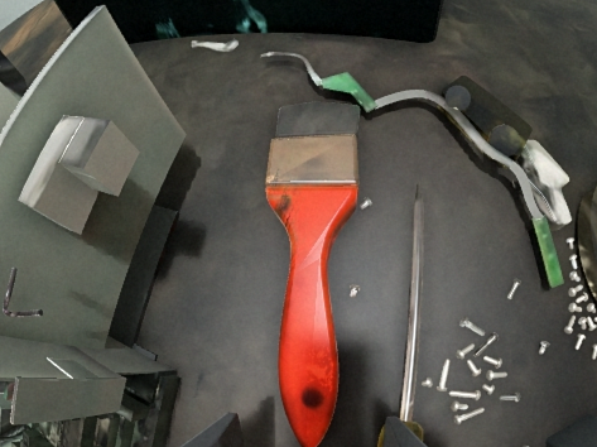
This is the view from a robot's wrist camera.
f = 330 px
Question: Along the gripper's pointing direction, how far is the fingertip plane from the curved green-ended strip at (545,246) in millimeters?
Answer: Roughly 70 mm ahead of the tips.

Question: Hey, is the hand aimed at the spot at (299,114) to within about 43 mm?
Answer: No

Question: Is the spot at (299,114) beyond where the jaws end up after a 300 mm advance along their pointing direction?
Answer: No

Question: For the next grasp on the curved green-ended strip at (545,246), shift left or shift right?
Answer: For the curved green-ended strip at (545,246), it's right.

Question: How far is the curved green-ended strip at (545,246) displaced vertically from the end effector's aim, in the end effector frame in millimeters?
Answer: Around 33 mm up, I think.

